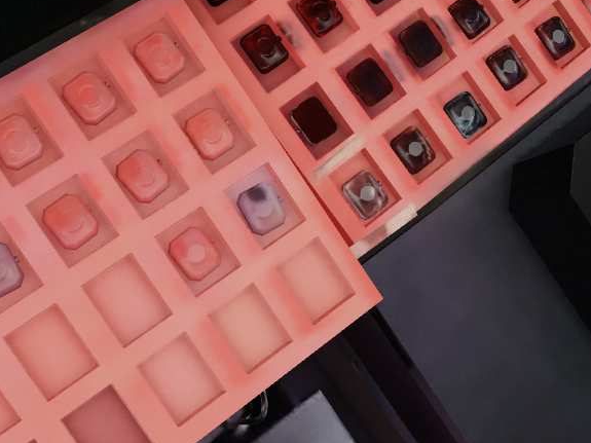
**Question:** I need to know which of the point at (357, 26) and the point at (67, 291) is farther from the camera.
(A) the point at (357, 26)
(B) the point at (67, 291)
**Answer:** A

**Question:** Compute the depth of the point at (11, 199) in camera coordinates.
(A) 44 centimetres
(B) 73 centimetres
**Answer:** B

**Question:** From the camera's point of view, how much farther is the point at (356, 331) than the point at (382, 111)?
(A) 79 centimetres
(B) 24 centimetres
(C) 36 centimetres
(D) 53 centimetres
**Answer:** D

**Question:** From where the camera is, is the point at (221, 430) the more distant one compared to the point at (164, 77)?
(A) No
(B) Yes
**Answer:** B

**Question:** Straight-line distance, the point at (357, 26) to the point at (67, 291)?
(A) 94 centimetres
(B) 60 centimetres
(C) 38 centimetres
**Answer:** C

**Question:** Measure the point at (164, 77) to the point at (221, 430), straight line.
(A) 59 centimetres
(B) 83 centimetres
**Answer:** A

